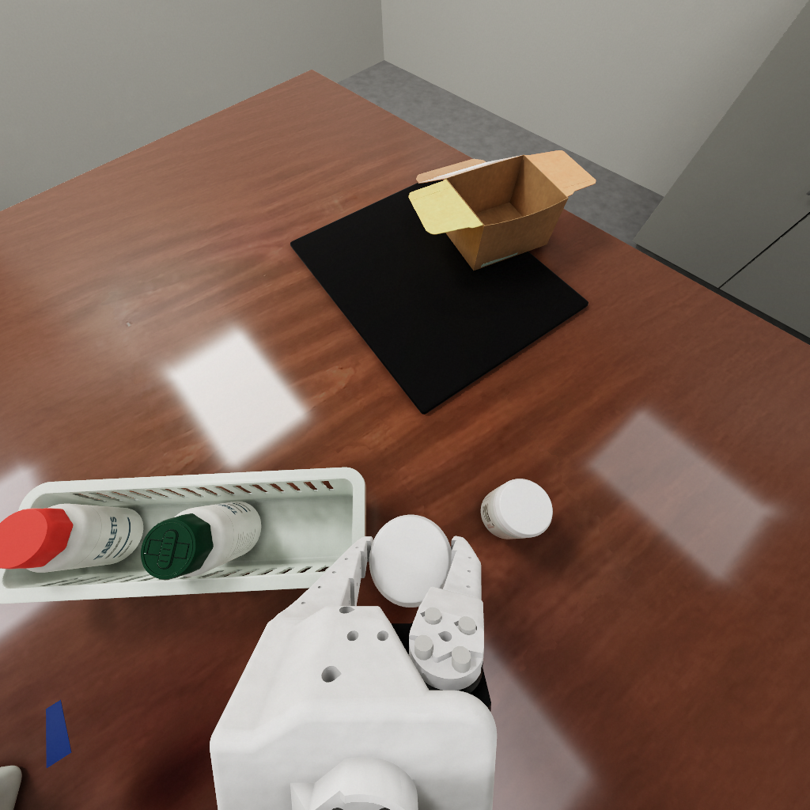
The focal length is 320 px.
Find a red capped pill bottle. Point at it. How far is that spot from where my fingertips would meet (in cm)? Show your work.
Where the fingertips would meet: pixel (402, 539), depth ≈ 17.1 cm
Red capped pill bottle: pixel (102, 526), depth ≈ 23.9 cm
Ahead = object depth − fingertip depth = 23.9 − 17.1 = 6.8 cm
Right of the fingertips ≈ -22.5 cm
Down from the fingertips ≈ 1.9 cm
Straight-line distance = √(ahead² + right² + down²) = √(6.8² + (-22.5)² + 1.9²) = 23.6 cm
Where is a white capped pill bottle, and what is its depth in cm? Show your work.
Pixel: (508, 507)
Edges: (515, 479), (518, 538)
Size in pixels = √((518 − 515)² + (538 − 479)²) = 59 px
True size ≈ 4.2 cm
Distance from the camera = focal length × true size ÷ size in pixels = 320 × 4.2 ÷ 59 = 22.8 cm
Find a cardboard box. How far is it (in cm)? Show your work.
Pixel: (538, 194)
Edges: (492, 160), (523, 252)
Size in pixels = √((523 − 492)² + (252 − 160)²) = 97 px
True size ≈ 11.1 cm
Distance from the camera = focal length × true size ÷ size in pixels = 320 × 11.1 ÷ 97 = 36.6 cm
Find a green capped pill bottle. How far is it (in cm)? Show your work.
Pixel: (244, 528)
Edges: (215, 504), (224, 563)
Size in pixels = √((224 − 215)² + (563 − 504)²) = 60 px
True size ≈ 4.2 cm
Distance from the camera = focal length × true size ÷ size in pixels = 320 × 4.2 ÷ 60 = 22.4 cm
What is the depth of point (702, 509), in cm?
28.3
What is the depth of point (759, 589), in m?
0.258
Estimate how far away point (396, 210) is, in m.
0.436
